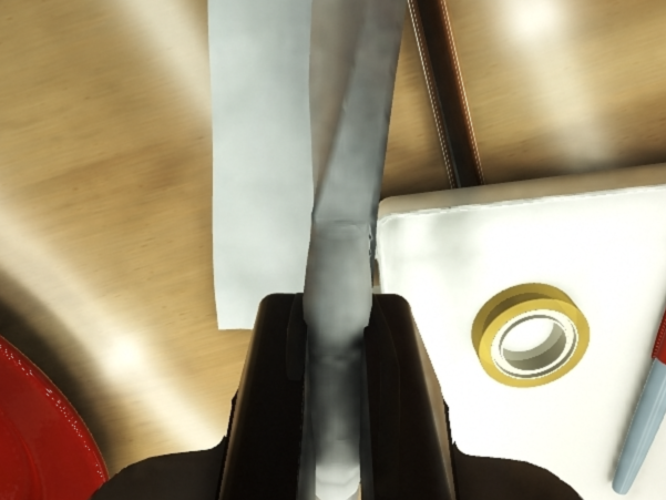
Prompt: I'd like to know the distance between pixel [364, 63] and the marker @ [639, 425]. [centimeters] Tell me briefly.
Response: Going straight from pixel [364, 63] to the marker @ [639, 425] covers 24.6 cm.

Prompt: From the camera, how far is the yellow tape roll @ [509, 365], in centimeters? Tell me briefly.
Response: The depth of the yellow tape roll @ [509, 365] is 21.7 cm.

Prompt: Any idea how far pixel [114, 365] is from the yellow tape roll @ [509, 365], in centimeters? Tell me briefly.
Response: The 3D distance between pixel [114, 365] and the yellow tape roll @ [509, 365] comes to 17.1 cm.

